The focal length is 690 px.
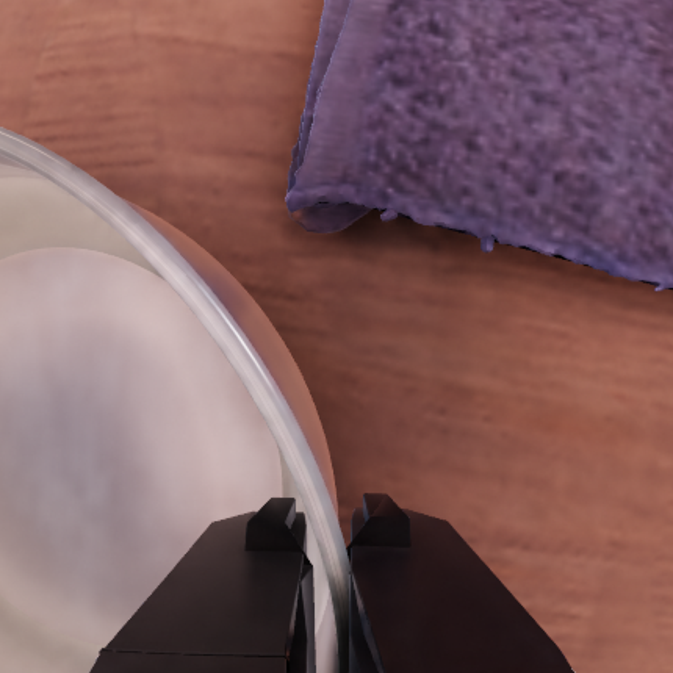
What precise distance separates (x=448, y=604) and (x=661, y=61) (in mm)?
87

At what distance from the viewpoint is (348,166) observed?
0.348 feet

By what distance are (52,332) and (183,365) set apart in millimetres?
26

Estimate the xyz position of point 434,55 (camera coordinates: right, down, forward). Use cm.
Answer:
(1.5, -4.3, 10.0)

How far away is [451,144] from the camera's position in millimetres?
102

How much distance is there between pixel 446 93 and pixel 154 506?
8.5 cm

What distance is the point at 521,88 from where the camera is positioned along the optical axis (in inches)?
3.88

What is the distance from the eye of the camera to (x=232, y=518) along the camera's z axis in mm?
74

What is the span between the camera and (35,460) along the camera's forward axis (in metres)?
0.120

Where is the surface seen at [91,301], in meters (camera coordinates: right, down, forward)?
(-0.041, -0.007, 0.112)

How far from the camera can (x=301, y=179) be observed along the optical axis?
0.106 meters

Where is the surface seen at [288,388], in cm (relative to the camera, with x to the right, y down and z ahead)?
(-0.5, 0.6, 7.8)

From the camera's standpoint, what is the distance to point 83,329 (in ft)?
0.372

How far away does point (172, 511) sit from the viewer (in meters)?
0.117

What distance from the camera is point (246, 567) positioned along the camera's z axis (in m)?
0.062

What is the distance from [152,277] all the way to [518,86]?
2.55 inches
